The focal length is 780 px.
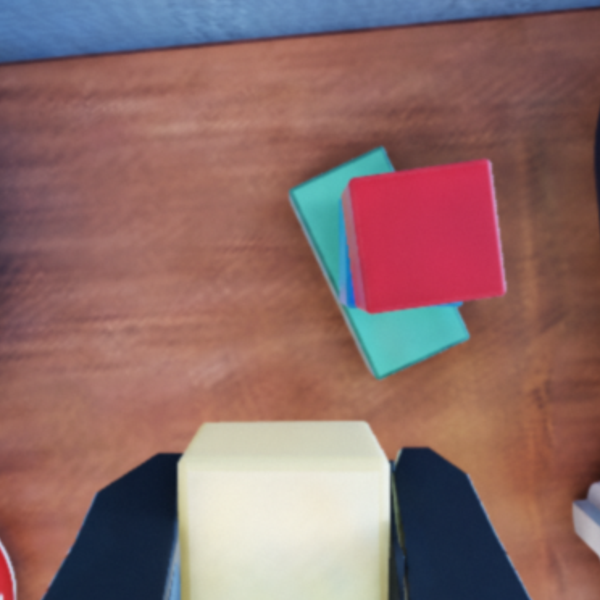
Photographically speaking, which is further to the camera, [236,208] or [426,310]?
[236,208]

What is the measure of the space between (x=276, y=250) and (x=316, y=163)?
0.101 ft

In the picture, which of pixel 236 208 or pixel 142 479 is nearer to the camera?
pixel 142 479

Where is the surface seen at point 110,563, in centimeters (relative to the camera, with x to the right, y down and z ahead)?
(-2.4, 3.4, 9.8)

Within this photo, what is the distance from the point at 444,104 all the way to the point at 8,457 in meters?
0.18

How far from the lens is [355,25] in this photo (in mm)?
257

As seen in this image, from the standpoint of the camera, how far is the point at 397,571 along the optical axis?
0.321ft

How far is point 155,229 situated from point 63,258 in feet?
0.10

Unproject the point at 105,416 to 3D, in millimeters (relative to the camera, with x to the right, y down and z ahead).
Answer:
(-64, 38, 253)

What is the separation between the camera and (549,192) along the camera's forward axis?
0.826 feet

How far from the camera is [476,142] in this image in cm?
25.1

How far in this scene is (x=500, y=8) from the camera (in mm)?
255

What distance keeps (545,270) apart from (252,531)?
0.18 m

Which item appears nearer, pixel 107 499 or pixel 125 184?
pixel 107 499

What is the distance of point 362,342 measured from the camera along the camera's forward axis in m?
0.22

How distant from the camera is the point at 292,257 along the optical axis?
252 millimetres

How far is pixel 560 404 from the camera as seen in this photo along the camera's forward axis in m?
0.25
